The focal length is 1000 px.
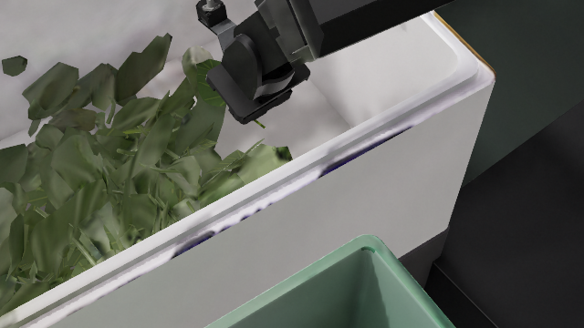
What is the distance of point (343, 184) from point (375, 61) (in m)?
0.245

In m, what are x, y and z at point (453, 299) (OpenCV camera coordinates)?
(0.214, 0.179, 1.318)

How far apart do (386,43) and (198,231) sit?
360 mm

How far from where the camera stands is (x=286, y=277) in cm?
105.6

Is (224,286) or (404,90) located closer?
(224,286)

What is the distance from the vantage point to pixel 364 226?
1.080m

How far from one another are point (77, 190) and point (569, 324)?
2.096 feet

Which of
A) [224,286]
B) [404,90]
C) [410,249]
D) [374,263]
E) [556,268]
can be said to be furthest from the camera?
[556,268]

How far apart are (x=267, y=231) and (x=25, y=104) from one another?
0.456 metres

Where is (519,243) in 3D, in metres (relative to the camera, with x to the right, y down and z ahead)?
(0.304, 0.107, 1.334)

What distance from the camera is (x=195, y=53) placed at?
1.229 m

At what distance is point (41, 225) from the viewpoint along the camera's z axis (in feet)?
3.679

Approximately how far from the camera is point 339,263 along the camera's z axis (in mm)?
703

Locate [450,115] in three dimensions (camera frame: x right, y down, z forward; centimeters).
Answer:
(15.8, -4.9, 99.6)

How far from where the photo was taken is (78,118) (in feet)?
4.130

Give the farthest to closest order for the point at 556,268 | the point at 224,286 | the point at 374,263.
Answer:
the point at 556,268 → the point at 224,286 → the point at 374,263

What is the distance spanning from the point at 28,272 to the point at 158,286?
0.327 meters

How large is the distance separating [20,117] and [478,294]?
0.628 m

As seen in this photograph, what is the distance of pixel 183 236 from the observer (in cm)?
88.0

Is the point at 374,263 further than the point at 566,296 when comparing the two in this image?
No

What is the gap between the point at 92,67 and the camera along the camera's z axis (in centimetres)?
127.4

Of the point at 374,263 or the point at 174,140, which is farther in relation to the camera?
the point at 174,140

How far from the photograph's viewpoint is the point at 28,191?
1.225 metres
